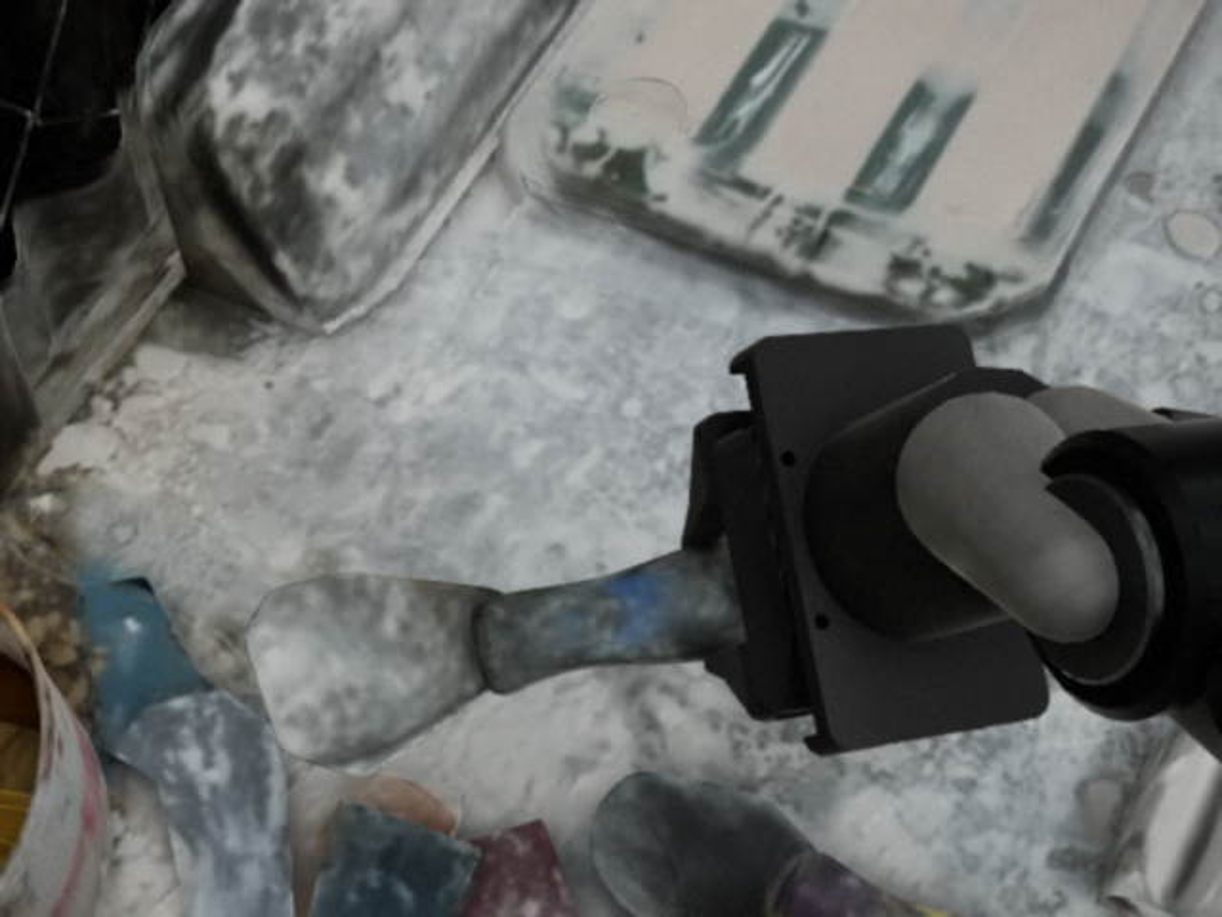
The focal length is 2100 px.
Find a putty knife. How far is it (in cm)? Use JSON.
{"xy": [417, 665], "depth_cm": 61.8}
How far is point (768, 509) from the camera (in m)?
0.507
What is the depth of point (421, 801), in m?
0.715
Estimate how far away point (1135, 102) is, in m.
0.858
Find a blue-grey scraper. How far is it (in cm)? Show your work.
Position in the image: (199, 776)
Edges: (142, 775), (257, 715)
Span in pixels = sqrt((257 - 142)**2 + (775 - 715)**2) = 130 px
Real span ~ 4.4 cm
Distance = focal length * real span / span in pixels = 2100 * 4.4 / 130 = 71.1 cm
